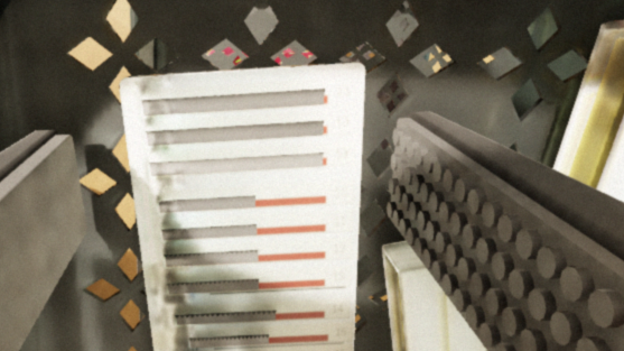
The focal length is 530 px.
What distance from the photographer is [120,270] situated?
122 mm

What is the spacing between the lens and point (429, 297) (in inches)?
4.71

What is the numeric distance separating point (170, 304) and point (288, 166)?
45 mm

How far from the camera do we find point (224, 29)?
109mm

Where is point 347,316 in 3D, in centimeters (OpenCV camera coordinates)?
(0.8, 3.5, 13.3)

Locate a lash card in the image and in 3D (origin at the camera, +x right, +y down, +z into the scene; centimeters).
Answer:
(267,334), at (-1.1, 4.0, 12.9)

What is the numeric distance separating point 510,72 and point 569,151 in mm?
21

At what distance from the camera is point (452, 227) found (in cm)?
7.8

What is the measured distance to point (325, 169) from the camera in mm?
120

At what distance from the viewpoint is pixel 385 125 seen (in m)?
0.12

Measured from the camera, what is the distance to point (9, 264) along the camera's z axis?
2.46 inches

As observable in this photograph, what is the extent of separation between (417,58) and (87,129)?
1.071ft

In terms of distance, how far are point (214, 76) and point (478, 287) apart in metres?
0.07

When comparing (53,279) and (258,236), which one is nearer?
(53,279)

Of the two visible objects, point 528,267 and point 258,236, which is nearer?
point 528,267

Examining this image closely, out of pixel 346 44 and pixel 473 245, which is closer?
pixel 473 245

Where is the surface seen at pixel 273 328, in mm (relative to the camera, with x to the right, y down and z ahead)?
(-10, 38, 131)

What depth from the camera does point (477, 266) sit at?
0.07 metres
